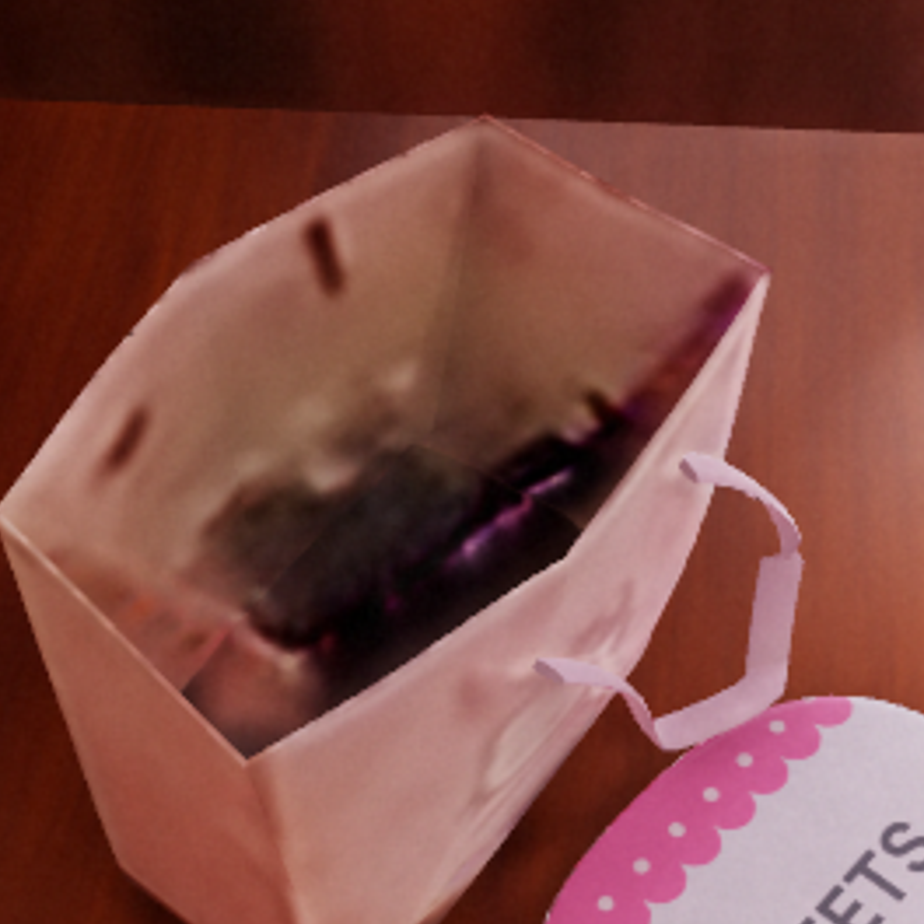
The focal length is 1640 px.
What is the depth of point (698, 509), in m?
0.313
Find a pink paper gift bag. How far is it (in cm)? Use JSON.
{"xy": [376, 799], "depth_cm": 25.7}
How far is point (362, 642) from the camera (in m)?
0.319
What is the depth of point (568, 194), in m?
0.288
